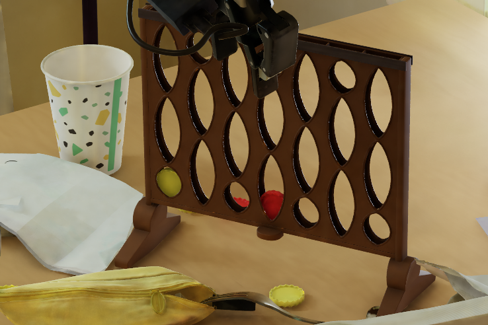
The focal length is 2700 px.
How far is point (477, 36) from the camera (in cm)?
295.6
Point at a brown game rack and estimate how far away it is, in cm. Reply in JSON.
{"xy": [402, 285], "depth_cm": 239.9}
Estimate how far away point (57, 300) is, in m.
2.348
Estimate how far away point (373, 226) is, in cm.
256.3
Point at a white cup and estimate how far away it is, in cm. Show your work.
Pixel: (88, 71)
Opposite edges: (50, 103), (126, 112)
Size in pixels = √((126 − 50)² + (112 − 103)²) = 77 px
Physical size ≈ 7.4 cm
Distance from the camera = focal length × physical size ÷ size in pixels = 2700 × 7.4 ÷ 77 = 259.5 cm
